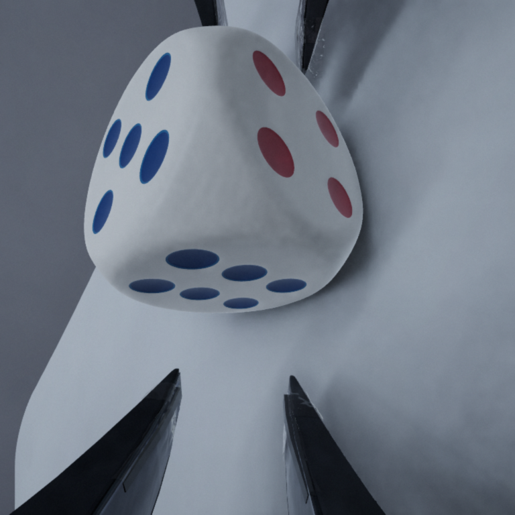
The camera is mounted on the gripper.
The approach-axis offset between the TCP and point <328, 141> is 2 in.
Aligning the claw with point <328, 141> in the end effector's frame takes 1 in to the right and 3 in up.
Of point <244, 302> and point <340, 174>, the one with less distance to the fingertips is point <244, 302>.
